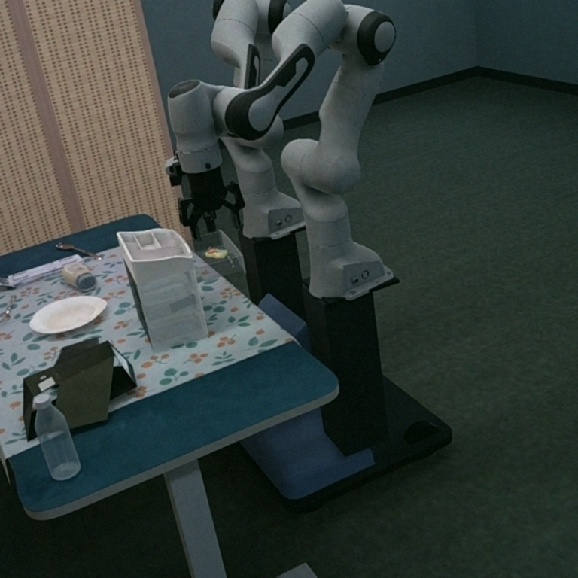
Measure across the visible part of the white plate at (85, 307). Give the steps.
Real span: about 20.7 cm
Opposite edges: (29, 323), (106, 304)
Span in the image = sqrt((106 - 29)^2 + (323 - 304)^2) = 79 px
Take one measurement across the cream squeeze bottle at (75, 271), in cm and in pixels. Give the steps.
Real span: about 6.8 cm
Opposite edges: (66, 281), (82, 264)
Span in the image = sqrt((82 - 66)^2 + (281 - 264)^2) = 23 px
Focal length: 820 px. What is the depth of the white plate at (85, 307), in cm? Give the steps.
Depth = focal length * real span / span in the image = 820 * 20.7 / 79 = 214.9 cm
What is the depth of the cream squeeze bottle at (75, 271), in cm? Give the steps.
Depth = focal length * real span / span in the image = 820 * 6.8 / 23 = 242.4 cm
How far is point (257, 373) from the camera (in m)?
1.836
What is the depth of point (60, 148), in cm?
312.5
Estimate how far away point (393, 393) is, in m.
2.781
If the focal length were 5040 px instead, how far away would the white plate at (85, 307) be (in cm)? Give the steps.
Depth = focal length * real span / span in the image = 5040 * 20.7 / 79 = 1320.6 cm
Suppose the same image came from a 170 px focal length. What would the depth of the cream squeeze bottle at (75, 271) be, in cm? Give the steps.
Depth = focal length * real span / span in the image = 170 * 6.8 / 23 = 50.3 cm
